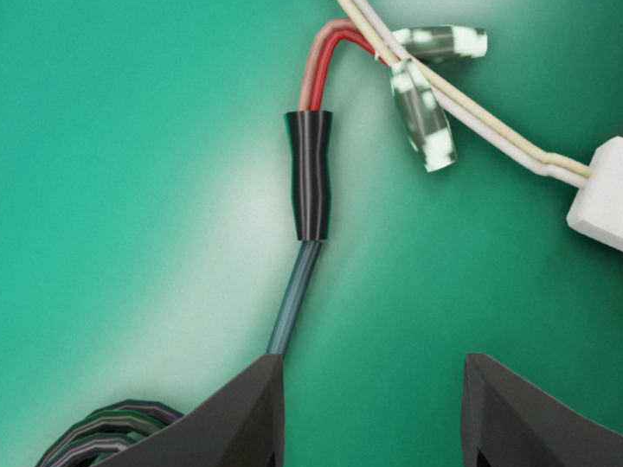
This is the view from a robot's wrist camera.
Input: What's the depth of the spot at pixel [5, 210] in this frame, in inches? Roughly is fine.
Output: 7 in
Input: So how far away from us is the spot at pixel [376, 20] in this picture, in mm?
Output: 162 mm
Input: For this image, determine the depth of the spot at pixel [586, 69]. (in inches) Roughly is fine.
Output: 7 in
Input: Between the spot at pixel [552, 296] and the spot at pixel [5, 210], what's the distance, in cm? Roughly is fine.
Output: 11 cm
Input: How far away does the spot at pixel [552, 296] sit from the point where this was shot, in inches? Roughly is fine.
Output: 7 in
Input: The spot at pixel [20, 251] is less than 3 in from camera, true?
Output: no
